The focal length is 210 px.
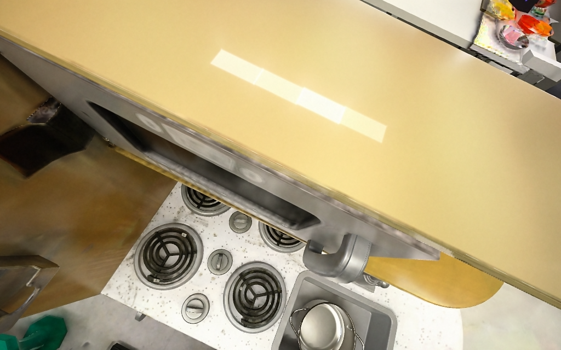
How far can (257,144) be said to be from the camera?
0.348 feet

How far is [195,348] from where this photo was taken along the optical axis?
2.805ft

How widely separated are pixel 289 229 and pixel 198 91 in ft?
0.587

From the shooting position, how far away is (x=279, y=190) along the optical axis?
0.438 ft

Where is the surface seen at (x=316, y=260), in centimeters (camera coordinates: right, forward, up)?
(3.2, 18.8, -7.6)

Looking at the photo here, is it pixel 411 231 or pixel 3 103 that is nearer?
pixel 411 231

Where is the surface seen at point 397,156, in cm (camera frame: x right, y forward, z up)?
(6.5, 11.8, 1.0)

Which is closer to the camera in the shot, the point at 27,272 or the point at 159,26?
the point at 159,26

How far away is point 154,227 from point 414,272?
0.492 m

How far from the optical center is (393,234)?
0.117 meters

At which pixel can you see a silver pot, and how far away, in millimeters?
(309, 331), 504 millimeters

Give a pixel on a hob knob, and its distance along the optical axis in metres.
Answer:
[192, 310], 0.408 metres

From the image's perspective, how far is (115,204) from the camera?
33.2 cm

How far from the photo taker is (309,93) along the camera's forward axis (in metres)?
0.123

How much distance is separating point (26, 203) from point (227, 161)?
0.772 ft

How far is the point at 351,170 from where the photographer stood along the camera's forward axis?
0.361 ft

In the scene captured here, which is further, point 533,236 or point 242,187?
point 242,187

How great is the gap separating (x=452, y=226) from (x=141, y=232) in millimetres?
528

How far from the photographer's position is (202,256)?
45.7 centimetres
